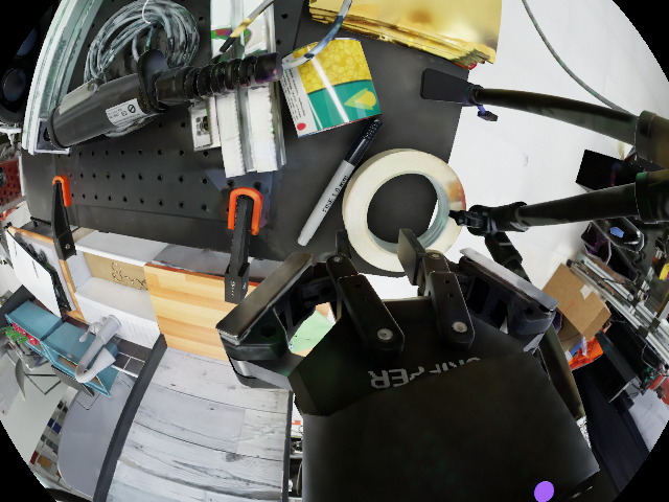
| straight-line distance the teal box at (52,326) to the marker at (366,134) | 940 millimetres |
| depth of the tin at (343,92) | 137 millimetres |
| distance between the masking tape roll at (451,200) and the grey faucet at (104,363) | 672 millimetres |
